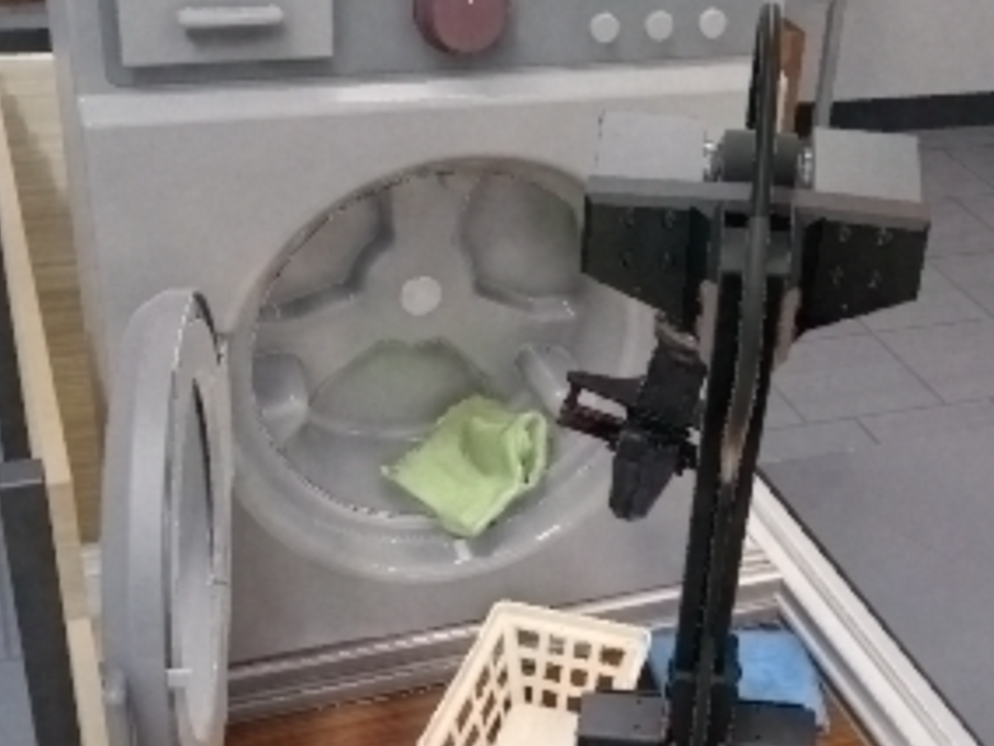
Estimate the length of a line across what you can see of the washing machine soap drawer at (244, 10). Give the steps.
Real size ≈ 9.9 cm
Opposite edges: (119, 14), (332, 8)
Apparent size = √((332 − 119)² + (14 − 8)²) = 213 px
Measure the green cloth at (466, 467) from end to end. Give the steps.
Real size ≈ 8.4 cm
Opposite edges: (426, 504), (529, 413)
Apparent size = √((529 − 426)² + (504 − 413)²) = 137 px
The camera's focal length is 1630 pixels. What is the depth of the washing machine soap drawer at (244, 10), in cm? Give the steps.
Distance from the camera = focal length × real size ÷ apparent size = 1630 × 9.9 ÷ 213 = 75.8 cm
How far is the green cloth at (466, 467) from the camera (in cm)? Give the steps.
Distance from the camera = focal length × real size ÷ apparent size = 1630 × 8.4 ÷ 137 = 99.9 cm
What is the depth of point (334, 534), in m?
0.972
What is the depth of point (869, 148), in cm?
51.6
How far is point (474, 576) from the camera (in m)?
1.003
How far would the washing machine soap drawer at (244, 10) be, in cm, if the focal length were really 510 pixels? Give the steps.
Distance from the camera = focal length × real size ÷ apparent size = 510 × 9.9 ÷ 213 = 23.7 cm
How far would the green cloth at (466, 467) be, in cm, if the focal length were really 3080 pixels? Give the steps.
Distance from the camera = focal length × real size ÷ apparent size = 3080 × 8.4 ÷ 137 = 188.8 cm
